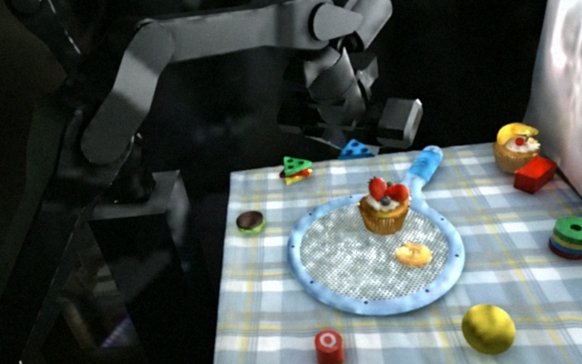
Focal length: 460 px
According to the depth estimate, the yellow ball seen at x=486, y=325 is 0.469 metres from the camera.
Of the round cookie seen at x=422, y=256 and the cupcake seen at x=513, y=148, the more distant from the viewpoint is the cupcake.
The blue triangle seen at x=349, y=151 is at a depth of 0.686 metres.
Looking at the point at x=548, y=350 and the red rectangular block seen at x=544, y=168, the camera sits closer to the point at x=548, y=350.
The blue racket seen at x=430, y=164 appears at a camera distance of 0.763 metres.
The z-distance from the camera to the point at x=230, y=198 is 0.781 metres.
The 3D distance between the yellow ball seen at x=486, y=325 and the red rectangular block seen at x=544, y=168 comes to 0.341 metres.
